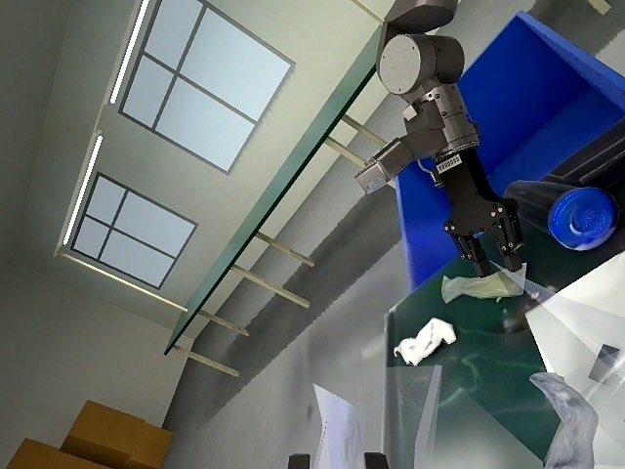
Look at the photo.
### Has the crumpled white tissue at column 437, row 329 got more than 28 centimetres of space between it and the camera? Yes or no?
Yes

### So how far away from us is pixel column 501, row 83 in this picture? No need to be exact. Say it as you would aloud.
One hundred twenty-seven centimetres

### From this vantage point, how far off is pixel column 455, row 139? No need to be exact. Say it as you would aloud.
Forty-seven centimetres

### camera-to-pixel column 562, row 128 minus camera-to-pixel column 594, row 285? No need to be exact. Say it as you would aloud.
Seventy-seven centimetres

### I'm trying to figure out if pixel column 491, row 140 or pixel column 368, row 163 is closer to the camera. Which?
Pixel column 368, row 163

### How far does pixel column 411, row 312 lie from the point of view of this shot? No need to be exact. Say it as you would aloud.
Seventy-eight centimetres

### Estimate the distance that separates the crumpled white tissue at column 437, row 329 and pixel column 455, row 139. No need to be exact. Say it as you would aloud.
Thirty-three centimetres

